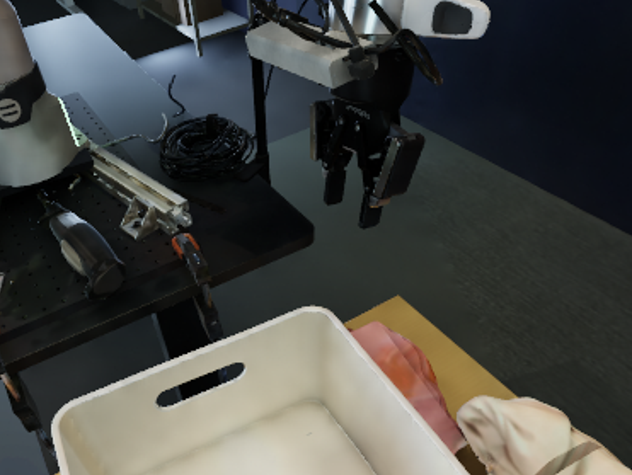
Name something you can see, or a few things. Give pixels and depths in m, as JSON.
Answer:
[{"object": "black cable coil", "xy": [172, 154], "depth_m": 0.878}]

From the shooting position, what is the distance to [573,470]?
487mm

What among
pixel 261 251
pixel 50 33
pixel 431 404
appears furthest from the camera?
pixel 50 33

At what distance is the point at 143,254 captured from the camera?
2.283 ft

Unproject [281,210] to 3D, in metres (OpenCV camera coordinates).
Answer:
(-0.053, -0.037, 0.789)

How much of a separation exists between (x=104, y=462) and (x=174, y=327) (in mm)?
346

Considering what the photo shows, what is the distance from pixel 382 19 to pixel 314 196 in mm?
1908

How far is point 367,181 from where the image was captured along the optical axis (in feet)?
1.76

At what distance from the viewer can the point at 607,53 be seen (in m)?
1.97

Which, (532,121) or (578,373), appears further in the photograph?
(532,121)

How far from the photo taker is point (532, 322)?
1.81 m

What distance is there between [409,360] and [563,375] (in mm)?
1221

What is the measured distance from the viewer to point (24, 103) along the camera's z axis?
2.306 ft

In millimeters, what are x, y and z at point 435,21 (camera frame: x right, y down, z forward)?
(90, -168, 467)

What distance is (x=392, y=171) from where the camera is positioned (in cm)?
50.6

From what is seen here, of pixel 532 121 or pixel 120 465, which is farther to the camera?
pixel 532 121

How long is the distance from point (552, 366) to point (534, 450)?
51.05 inches

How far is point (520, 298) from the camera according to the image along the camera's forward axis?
1.90 meters
